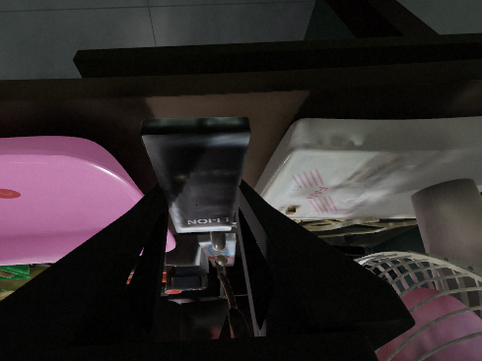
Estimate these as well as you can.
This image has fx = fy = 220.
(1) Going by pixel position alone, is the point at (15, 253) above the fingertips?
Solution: No.
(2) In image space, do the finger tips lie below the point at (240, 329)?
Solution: No.
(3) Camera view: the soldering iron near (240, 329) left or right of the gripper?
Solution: Right!
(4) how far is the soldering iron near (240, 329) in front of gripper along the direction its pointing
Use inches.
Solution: 0.3 in ahead.
